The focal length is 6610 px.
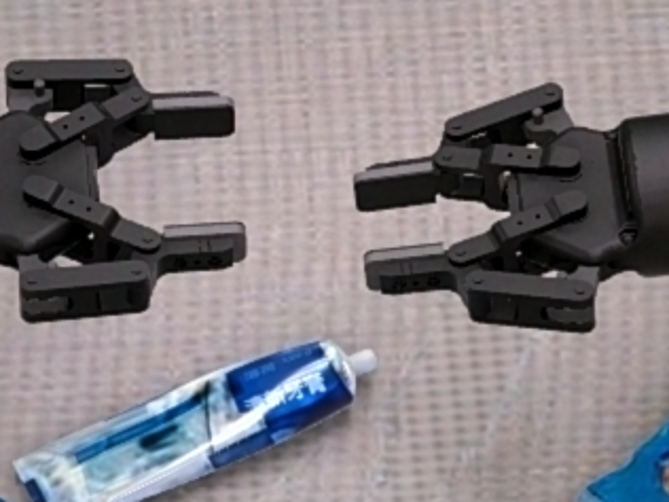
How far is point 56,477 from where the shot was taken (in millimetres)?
3252

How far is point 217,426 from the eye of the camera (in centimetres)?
325.0

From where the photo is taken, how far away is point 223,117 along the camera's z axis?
3.06 meters

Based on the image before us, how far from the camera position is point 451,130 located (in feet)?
10.13

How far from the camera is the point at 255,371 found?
3265 millimetres
